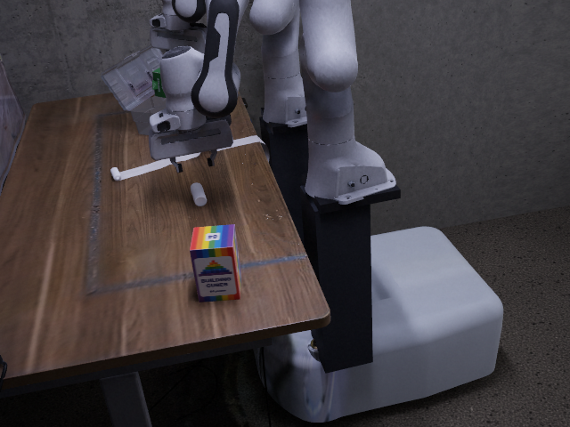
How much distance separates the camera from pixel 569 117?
115.34 inches

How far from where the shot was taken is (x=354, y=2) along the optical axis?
8.183 feet

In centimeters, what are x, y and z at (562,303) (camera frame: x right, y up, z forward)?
(105.4, -34.3, 256.4)

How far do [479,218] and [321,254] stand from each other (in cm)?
163.1

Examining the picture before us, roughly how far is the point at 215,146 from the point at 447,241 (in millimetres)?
1059

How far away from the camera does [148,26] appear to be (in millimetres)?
2391

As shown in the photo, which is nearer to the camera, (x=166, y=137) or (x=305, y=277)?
(x=305, y=277)

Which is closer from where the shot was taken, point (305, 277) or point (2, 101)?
point (305, 277)

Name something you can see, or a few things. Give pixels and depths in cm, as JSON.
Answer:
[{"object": "rainbow coloured box", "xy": [223, 274], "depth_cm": 131.0}, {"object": "white roll", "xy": [198, 192], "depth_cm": 168.5}, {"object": "white bandage", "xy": [117, 176], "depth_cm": 183.1}]

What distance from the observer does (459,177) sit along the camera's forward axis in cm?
296.8

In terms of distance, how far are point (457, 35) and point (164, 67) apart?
4.996ft

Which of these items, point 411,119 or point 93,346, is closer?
point 93,346

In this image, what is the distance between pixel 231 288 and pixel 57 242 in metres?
0.507

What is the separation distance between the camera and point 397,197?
163.9 centimetres

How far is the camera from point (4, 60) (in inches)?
92.61

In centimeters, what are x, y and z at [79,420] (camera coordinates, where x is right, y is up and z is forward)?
(-68.3, -68.9, 224.7)

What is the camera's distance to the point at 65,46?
7.772 feet

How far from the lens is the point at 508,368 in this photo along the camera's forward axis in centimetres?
229.6
